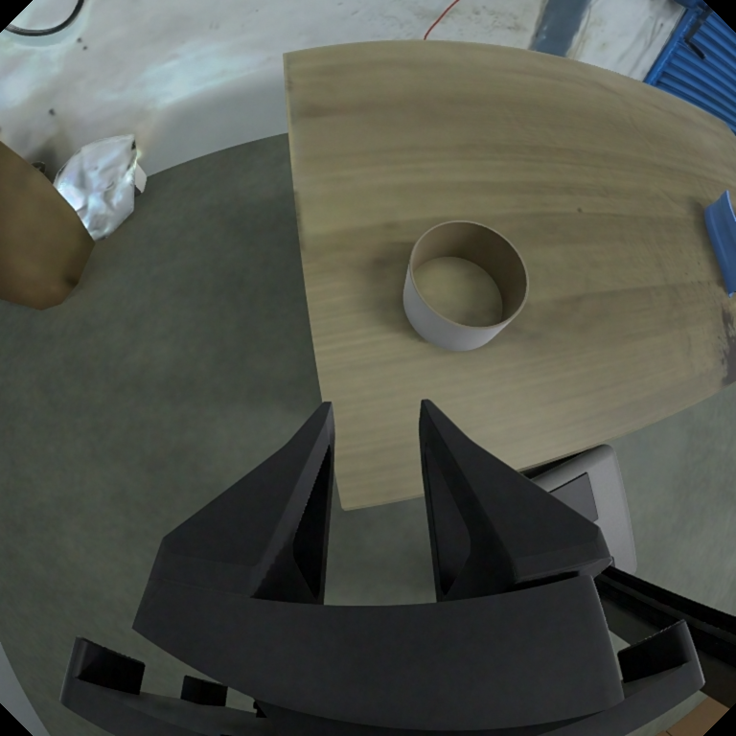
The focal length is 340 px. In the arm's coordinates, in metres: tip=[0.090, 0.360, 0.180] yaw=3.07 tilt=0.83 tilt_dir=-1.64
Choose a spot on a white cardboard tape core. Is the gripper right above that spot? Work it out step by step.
White cardboard tape core: at (449, 334)
Spot straight below the gripper: (374, 427)
Offset right in the image: about 0.048 m
Offset up in the image: about 0.056 m
Image right, in the arm's axes = (cos(yaw), sin(yaw)) = (cos(3.07), sin(3.07)) = (-0.997, 0.072)
Image up, in the arm's axes = (-sin(yaw), cos(yaw)) = (-0.072, -0.997)
Move = offset right * image right + offset up * image up = 0.048 * (-0.997, 0.072) + 0.056 * (-0.072, -0.997) = (-0.052, -0.052) m
New position = tip + move = (0.090, 0.360) + (-0.052, -0.052) = (0.038, 0.308) m
Length of the move = sqrt((-0.052)^2 + (-0.052)^2) = 0.074 m
Lined up (within 0.02 m)? 0.074 >= 0.02, so no
